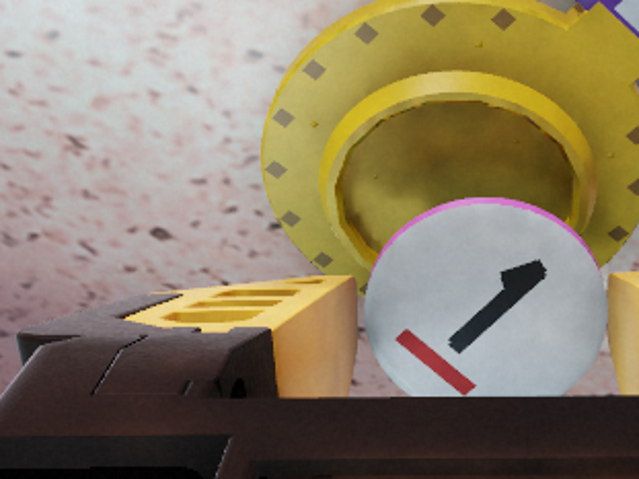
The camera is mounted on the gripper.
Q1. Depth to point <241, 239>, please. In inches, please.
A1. 8.0 inches

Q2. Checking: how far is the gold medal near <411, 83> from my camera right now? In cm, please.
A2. 16.3 centimetres

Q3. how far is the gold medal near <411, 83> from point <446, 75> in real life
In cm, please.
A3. 0.6 centimetres

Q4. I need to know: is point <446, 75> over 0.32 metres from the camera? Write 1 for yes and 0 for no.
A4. 0

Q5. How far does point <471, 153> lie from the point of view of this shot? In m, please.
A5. 0.172 metres

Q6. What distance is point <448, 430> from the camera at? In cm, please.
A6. 7.7 centimetres

